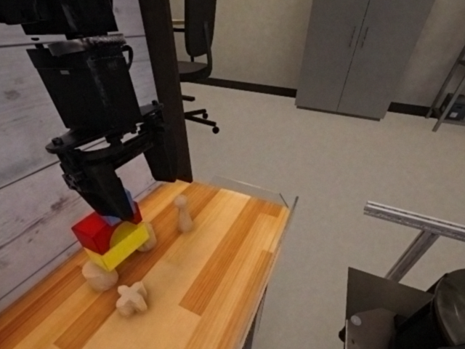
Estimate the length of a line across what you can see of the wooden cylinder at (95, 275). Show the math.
Physical size ~ 3.9 cm
Edge pixels: (82, 270), (115, 283)
Apparent size = sqrt((115 - 82)**2 + (283 - 270)**2) = 35 px
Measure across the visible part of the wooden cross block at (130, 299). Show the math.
Physical size ~ 3.4 cm
Edge pixels: (116, 303), (146, 296)
Apparent size = sqrt((146 - 116)**2 + (303 - 296)**2) = 31 px
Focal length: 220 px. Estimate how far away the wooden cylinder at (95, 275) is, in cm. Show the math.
Depth = focal length * physical size / apparent size = 220 * 3.9 / 35 = 24.5 cm
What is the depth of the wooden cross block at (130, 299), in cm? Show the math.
Depth = focal length * physical size / apparent size = 220 * 3.4 / 31 = 24.1 cm
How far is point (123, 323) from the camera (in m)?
0.24
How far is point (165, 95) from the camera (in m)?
0.35
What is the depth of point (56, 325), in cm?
23.8
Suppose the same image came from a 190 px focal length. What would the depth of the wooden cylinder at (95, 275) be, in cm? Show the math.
Depth = focal length * physical size / apparent size = 190 * 3.9 / 35 = 21.2 cm
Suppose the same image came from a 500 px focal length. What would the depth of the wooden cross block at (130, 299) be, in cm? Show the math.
Depth = focal length * physical size / apparent size = 500 * 3.4 / 31 = 54.8 cm
